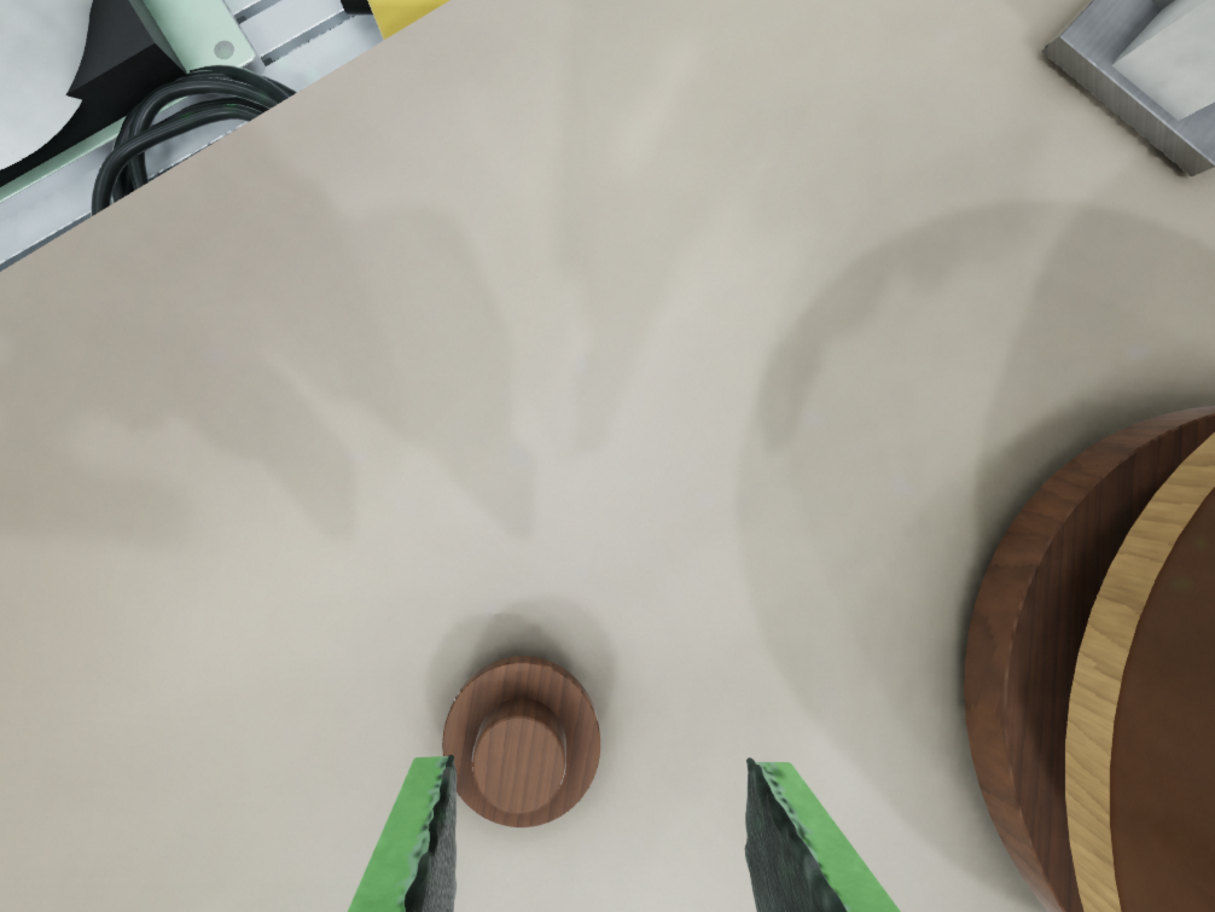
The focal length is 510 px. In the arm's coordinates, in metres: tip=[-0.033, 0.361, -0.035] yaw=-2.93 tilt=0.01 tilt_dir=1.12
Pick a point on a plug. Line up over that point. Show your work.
Plug: at (503, 755)
Spot straight below the gripper: (580, 662)
Gap right in the image ≈ -0.019 m
Gap up in the image ≈ -0.012 m
Image right, in the arm's axes = (cos(yaw), sin(yaw)) = (cos(-2.93), sin(-2.93)) = (-0.978, -0.210)
Image up, in the arm's axes = (-sin(yaw), cos(yaw)) = (0.210, -0.978)
Move = gap right * image right + gap up * image up = -0.019 * (-0.978, -0.210) + (-0.012) * (0.210, -0.978) = (0.016, 0.016) m
New position = tip + move = (-0.033, 0.361) + (0.016, 0.016) = (-0.017, 0.377) m
Length of the move = sqrt(0.016^2 + 0.016^2) = 0.023 m
Already lined up (within 0.02 m)? 0.023 >= 0.02, so no
